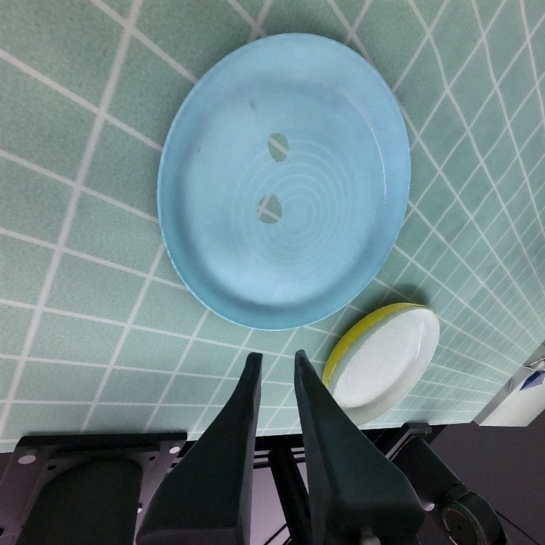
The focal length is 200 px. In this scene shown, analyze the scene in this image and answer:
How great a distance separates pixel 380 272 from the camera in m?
0.224

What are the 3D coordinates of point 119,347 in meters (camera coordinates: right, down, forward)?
(-0.113, 0.055, 0.151)

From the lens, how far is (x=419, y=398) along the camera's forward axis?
1.383 ft

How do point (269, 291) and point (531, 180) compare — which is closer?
point (269, 291)

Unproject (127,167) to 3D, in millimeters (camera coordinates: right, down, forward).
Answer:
(-80, -58, 113)

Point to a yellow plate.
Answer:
[379,315]

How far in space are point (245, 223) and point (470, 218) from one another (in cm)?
27.1

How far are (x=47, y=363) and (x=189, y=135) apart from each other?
6.86 inches

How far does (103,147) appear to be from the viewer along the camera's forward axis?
10.7 cm

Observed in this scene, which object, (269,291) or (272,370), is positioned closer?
(269,291)

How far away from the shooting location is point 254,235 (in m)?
0.150

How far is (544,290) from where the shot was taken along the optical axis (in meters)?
0.433

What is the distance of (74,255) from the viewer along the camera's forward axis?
12.0 centimetres

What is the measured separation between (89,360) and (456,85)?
0.354 meters

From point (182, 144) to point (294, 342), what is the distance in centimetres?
19.2

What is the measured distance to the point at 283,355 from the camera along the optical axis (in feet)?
0.720

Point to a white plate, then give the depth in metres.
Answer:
(362, 375), 0.268 metres

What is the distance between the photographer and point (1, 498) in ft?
0.515

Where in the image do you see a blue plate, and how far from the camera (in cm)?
(261, 285), 16.9 cm
